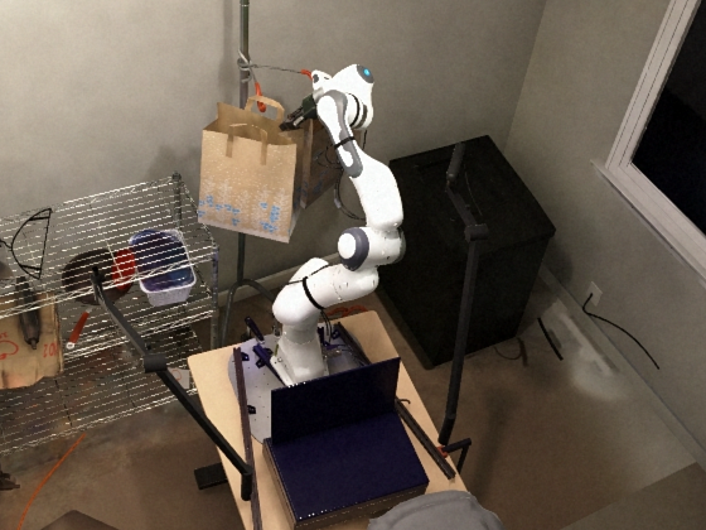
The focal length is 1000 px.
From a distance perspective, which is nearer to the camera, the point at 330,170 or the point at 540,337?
the point at 330,170

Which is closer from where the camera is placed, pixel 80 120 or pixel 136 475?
pixel 80 120

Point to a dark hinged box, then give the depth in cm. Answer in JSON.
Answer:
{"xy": [359, 462], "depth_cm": 297.4}

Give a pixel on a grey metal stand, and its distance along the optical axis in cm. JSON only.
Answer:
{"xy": [245, 5], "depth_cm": 315.3}

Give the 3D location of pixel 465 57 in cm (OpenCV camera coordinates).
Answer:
(45.6, -84.0, 410.1)

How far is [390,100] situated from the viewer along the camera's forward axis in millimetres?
4054

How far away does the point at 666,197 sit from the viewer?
3.816 metres

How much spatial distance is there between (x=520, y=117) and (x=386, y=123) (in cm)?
71.7

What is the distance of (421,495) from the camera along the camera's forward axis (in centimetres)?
295.6

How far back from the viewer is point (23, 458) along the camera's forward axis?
383.6 centimetres

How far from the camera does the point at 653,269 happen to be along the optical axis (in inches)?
158.53

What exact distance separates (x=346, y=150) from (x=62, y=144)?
1.128 meters

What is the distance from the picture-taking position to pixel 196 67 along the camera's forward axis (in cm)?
343.4

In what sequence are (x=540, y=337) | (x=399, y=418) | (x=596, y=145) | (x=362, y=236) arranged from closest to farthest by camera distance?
(x=362, y=236) < (x=399, y=418) < (x=596, y=145) < (x=540, y=337)

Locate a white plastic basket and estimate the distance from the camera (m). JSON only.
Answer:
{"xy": [172, 297], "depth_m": 3.508}

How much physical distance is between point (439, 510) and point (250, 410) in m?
0.682

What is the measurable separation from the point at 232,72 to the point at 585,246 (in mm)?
1765

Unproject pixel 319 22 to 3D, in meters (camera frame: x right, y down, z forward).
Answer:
(-0.119, -0.859, 3.572)

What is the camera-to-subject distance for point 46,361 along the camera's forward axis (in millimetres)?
3303

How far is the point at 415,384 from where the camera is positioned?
4254 millimetres
